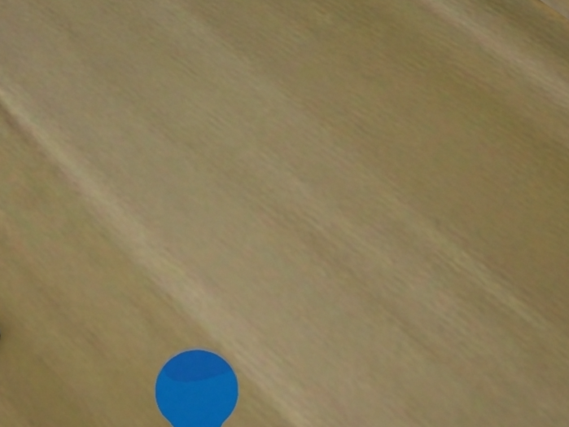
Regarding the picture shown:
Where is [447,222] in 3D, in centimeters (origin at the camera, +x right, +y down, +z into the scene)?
(4.5, 0.2, 26.7)

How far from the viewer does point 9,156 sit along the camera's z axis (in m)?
0.28

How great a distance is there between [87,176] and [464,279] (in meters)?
0.11

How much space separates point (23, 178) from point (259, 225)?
2.76 inches

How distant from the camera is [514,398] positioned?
235mm

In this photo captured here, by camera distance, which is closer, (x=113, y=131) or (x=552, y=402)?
(x=552, y=402)

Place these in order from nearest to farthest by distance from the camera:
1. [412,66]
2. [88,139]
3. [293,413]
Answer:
[293,413], [88,139], [412,66]

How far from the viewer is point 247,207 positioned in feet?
0.88

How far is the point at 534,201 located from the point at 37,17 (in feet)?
0.56

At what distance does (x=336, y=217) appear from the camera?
0.27 m

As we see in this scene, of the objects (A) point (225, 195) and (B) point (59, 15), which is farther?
(B) point (59, 15)

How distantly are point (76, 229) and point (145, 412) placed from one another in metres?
0.06

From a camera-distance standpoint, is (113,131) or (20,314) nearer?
(20,314)

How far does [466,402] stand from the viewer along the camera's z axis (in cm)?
23.4

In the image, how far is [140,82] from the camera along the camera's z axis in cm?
29.5

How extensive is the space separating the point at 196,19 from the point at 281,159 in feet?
0.21

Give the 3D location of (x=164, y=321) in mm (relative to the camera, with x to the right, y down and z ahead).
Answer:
(-31, 28, 245)

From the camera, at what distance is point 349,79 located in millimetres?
298

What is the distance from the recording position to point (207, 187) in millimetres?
272

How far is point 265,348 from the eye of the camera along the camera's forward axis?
0.24m

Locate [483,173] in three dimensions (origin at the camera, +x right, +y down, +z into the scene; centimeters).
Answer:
(5.8, -1.2, 27.8)

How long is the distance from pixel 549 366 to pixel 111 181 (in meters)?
0.13

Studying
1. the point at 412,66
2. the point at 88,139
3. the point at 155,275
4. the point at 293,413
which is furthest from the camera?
the point at 412,66
